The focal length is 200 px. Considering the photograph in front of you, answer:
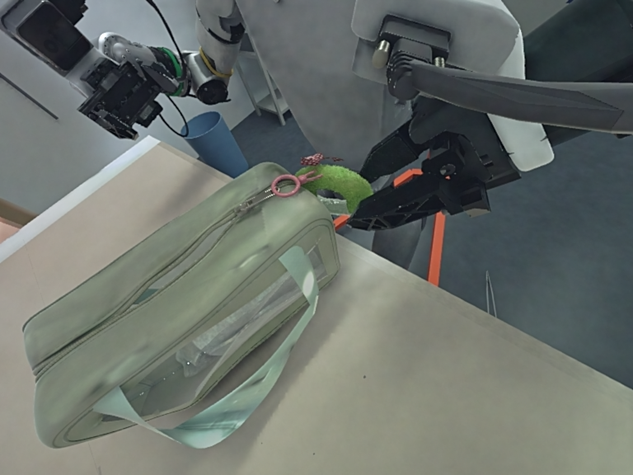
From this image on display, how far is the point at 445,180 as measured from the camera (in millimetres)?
108

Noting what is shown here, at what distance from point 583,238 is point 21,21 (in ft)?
5.460

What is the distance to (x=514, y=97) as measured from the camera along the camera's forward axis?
0.034 metres

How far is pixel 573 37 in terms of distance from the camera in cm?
7.0

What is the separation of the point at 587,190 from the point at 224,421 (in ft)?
5.706

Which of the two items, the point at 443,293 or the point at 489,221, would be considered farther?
the point at 489,221

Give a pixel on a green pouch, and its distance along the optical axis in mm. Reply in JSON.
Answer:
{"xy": [233, 290], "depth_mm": 141}

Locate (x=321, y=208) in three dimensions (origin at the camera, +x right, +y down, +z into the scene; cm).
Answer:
(0.4, -2.4, 16.3)

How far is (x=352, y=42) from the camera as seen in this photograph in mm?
189

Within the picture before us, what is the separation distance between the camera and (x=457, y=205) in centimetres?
10.5

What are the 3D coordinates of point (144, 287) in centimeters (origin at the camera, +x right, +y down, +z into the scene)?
(-12.9, 3.7, 15.2)

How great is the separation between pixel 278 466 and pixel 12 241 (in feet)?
2.692

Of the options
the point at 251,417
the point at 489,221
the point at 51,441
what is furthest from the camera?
the point at 489,221

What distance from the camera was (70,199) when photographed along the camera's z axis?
552mm

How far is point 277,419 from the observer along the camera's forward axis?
218 mm

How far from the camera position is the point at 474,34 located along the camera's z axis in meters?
0.067

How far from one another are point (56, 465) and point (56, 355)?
0.264m

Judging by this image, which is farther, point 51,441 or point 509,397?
point 509,397
